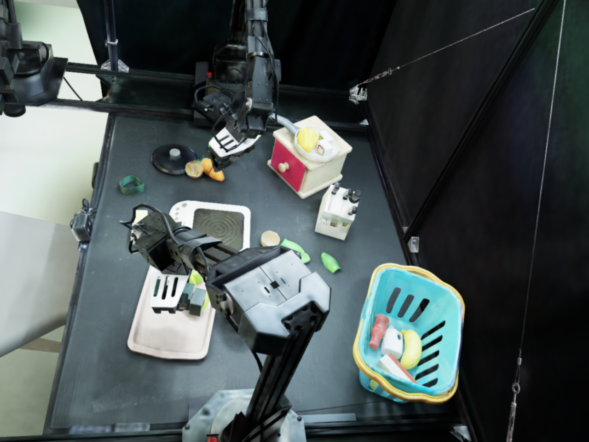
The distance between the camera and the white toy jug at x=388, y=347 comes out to 39.8 inches.
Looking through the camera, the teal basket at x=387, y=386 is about 33.5 inches away.
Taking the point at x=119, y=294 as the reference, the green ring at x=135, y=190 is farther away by 6.7 inches.
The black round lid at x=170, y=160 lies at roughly 49.4 inches from the camera.
